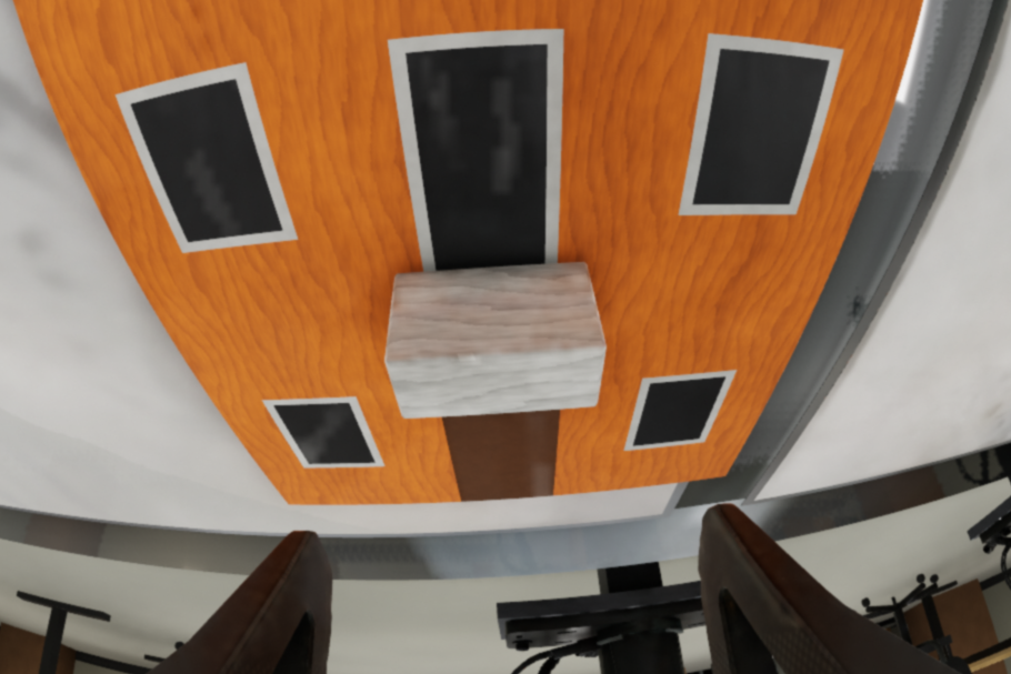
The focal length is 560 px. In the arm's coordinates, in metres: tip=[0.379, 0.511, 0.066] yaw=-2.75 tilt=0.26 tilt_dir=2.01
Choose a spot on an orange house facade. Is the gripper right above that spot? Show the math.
Orange house facade: pixel (510, 243)
Where the gripper would land: (502, 388)
Error right in the image ≈ 0.004 m
Error up in the image ≈ 0.018 m
Image right, in the arm's axes = (cos(yaw), sin(yaw)) = (cos(-2.75), sin(-2.75)) = (-0.924, -0.382)
Image up, in the arm's axes = (-sin(yaw), cos(yaw)) = (0.382, -0.924)
Move = error right × image right + error up × image up = 0.004 × (-0.924, -0.382) + 0.018 × (0.382, -0.924) = (0.003, -0.018) m
New position = tip + move = (0.379, 0.511) + (0.003, -0.018) = (0.382, 0.493) m
Length of the move = √(0.003² + (-0.018)²) = 0.018 m
Lined up (within 0.02 m)? 0.018 < 0.02, so yes
